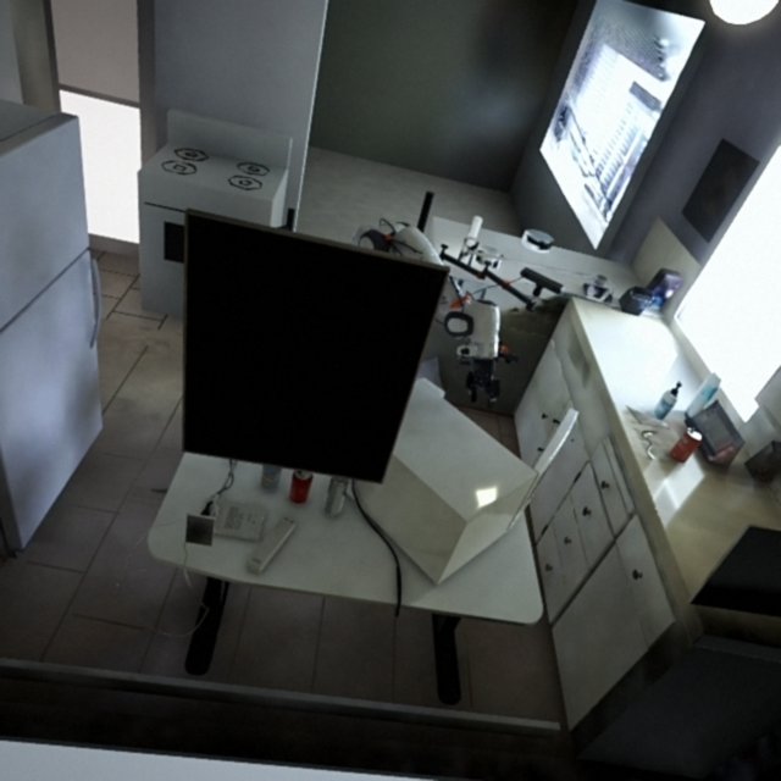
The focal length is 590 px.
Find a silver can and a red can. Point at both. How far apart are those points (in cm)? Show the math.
Silver can: pixel (336, 485), depth ≈ 179.9 cm
Red can: pixel (694, 438), depth ≈ 213.6 cm
Offset in the image plane ≈ 128.3 cm
Depth offset = 213.6 − 179.9 = 33.7 cm
Straight-line distance = √(offset in the image plane² + depth offset²) = √(128.3² + 33.7²) = 132.7 cm
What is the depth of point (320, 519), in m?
1.867
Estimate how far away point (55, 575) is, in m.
2.299
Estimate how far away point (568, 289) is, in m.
3.208
